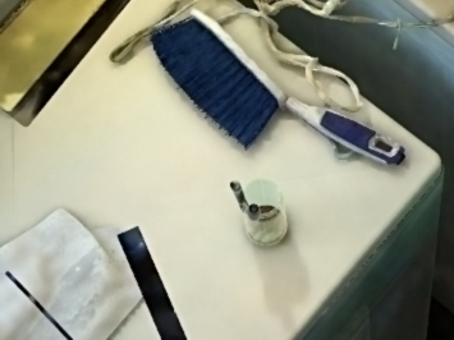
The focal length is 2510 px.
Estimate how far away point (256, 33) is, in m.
2.834
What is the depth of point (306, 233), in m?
2.739
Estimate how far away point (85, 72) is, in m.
2.814
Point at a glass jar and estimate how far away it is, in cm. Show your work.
Location: (271, 207)
Edges: (243, 216), (283, 201)
Span in the image = √((283 − 243)² + (216 − 201)²) = 43 px
Physical span ≈ 4.7 cm
Depth = focal length × physical span ÷ span in the image = 2510 × 4.7 ÷ 43 = 274.3 cm
